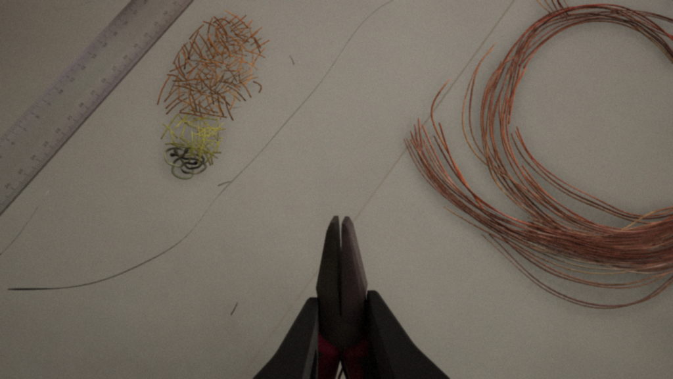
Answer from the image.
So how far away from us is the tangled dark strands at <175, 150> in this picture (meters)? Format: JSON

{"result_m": 0.225}

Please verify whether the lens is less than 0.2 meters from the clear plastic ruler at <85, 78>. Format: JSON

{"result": false}

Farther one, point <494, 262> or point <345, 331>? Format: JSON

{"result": "point <494, 262>"}

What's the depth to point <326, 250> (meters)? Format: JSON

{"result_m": 0.110}

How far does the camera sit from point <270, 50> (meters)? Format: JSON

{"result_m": 0.253}

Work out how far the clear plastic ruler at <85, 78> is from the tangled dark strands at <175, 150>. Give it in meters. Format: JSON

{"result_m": 0.079}

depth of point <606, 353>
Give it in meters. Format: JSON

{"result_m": 0.211}

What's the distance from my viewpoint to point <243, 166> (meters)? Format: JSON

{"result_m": 0.230}

